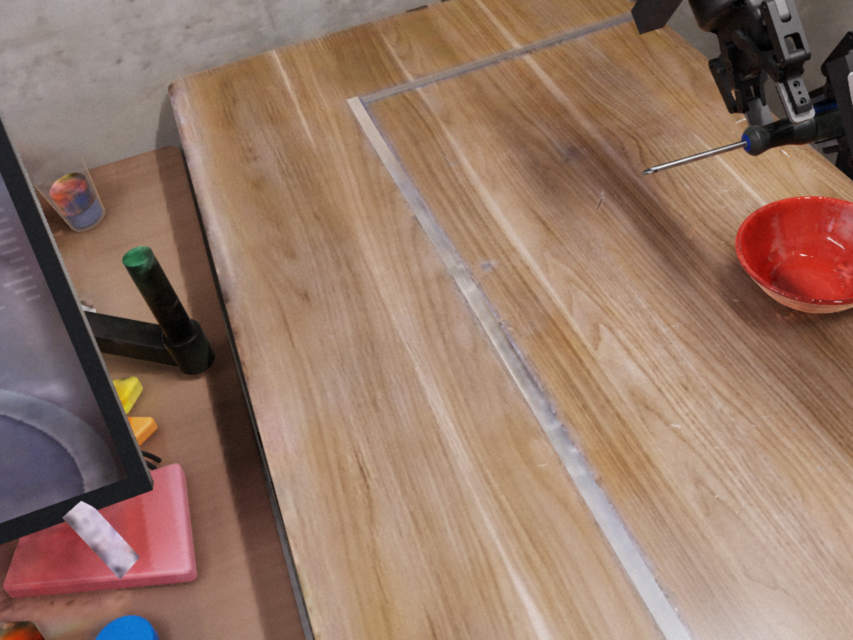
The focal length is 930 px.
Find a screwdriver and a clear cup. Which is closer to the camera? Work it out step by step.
Screwdriver: pixel (761, 135), depth ≈ 83.7 cm
Clear cup: pixel (87, 207), depth ≈ 139.5 cm
Depths: 83.7 < 139.5
Closer to the camera: screwdriver
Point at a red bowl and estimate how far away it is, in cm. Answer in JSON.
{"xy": [777, 239], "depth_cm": 100.9}
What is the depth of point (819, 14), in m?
1.817
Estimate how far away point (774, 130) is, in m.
0.843
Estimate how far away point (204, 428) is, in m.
1.109
